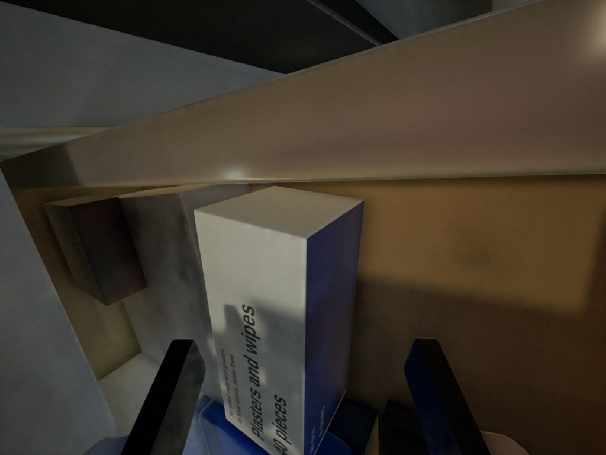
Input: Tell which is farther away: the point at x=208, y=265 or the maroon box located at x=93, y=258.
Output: maroon box located at x=93, y=258
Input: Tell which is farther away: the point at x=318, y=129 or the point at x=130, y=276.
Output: point at x=130, y=276
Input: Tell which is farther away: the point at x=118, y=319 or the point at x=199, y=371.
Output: point at x=118, y=319
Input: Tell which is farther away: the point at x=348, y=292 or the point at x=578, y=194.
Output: point at x=348, y=292
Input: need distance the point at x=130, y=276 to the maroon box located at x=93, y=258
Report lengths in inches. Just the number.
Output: 1.0
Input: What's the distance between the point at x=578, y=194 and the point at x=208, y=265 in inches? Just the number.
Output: 5.4
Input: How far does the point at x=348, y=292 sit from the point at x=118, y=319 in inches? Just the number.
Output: 8.3
